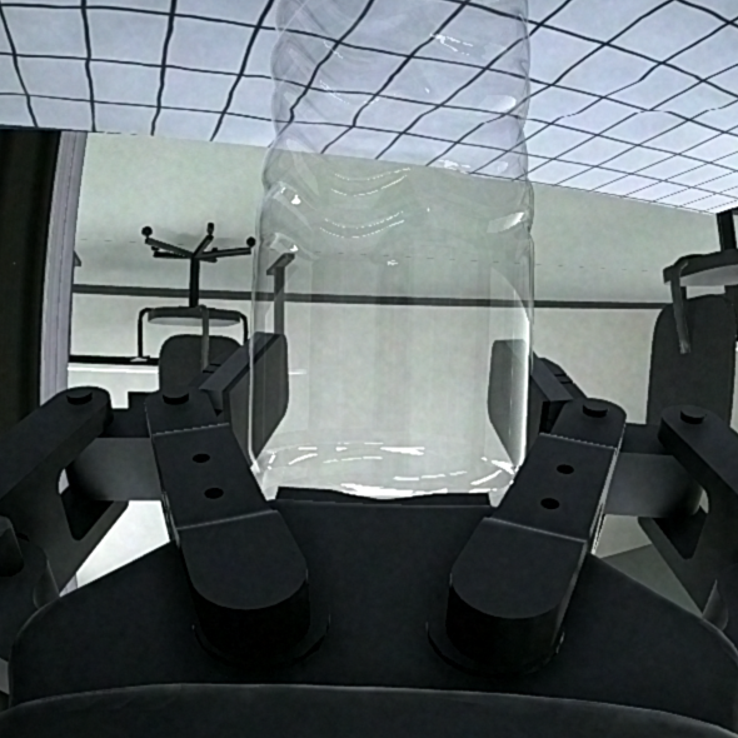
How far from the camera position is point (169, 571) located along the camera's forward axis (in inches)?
2.82

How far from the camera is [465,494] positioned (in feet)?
0.297

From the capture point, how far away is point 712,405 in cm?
178.2

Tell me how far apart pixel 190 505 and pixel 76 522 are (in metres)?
0.046

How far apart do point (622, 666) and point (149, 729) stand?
0.164 ft

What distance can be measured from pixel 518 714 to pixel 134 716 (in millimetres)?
19

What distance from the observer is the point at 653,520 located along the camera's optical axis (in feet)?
0.357

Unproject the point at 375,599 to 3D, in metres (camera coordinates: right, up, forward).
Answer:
(0.001, -0.027, 0.069)

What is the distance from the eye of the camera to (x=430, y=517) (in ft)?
0.275

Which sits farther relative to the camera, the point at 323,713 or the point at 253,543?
the point at 253,543

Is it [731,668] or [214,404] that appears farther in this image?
[214,404]

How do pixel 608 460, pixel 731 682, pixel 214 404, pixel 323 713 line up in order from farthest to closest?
pixel 214 404
pixel 608 460
pixel 731 682
pixel 323 713

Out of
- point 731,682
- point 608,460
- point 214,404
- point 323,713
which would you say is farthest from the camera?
point 214,404

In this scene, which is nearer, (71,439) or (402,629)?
(402,629)

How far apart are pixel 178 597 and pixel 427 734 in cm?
5.0

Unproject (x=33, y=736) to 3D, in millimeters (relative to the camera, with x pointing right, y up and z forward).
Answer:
(-18, -21, 27)

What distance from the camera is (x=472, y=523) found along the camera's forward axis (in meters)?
0.082

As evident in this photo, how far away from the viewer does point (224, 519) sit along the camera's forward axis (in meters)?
0.072

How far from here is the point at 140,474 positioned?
0.364 ft

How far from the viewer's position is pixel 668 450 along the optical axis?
0.103 m

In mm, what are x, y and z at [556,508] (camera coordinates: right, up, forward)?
(24, -19, 77)

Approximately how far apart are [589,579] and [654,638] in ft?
0.040
